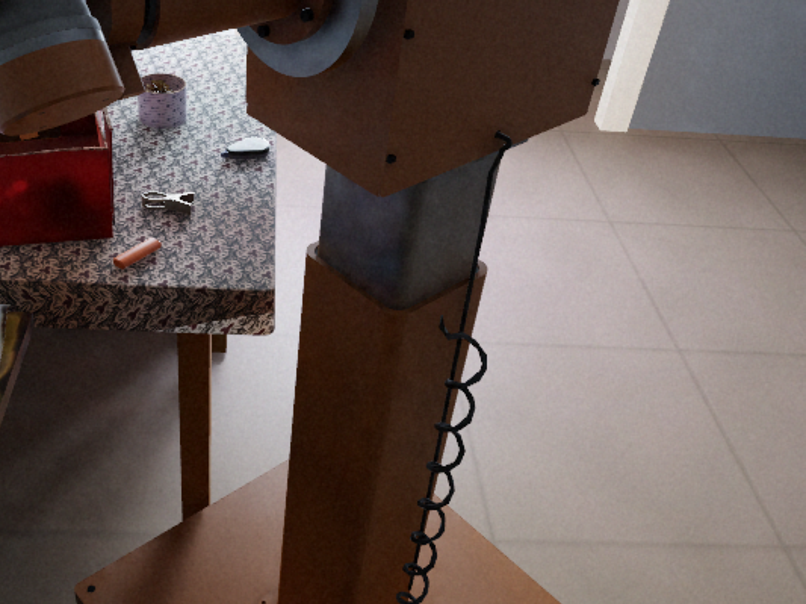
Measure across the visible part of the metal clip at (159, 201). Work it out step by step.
Physical size ~ 7.0 cm
Endpoints: (142, 201), (191, 203)
Size in the image = sqrt((191 - 142)**2 + (203 - 201)**2) = 49 px
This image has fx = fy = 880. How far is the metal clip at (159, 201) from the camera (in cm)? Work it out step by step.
Depth = focal length * physical size / size in the image = 880 * 7.0 / 49 = 125.7 cm
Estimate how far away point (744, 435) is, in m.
2.015
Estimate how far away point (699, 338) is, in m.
2.286
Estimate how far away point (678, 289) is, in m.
2.451
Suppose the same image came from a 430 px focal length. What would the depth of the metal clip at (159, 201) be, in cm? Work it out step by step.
Depth = focal length * physical size / size in the image = 430 * 7.0 / 49 = 61.4 cm
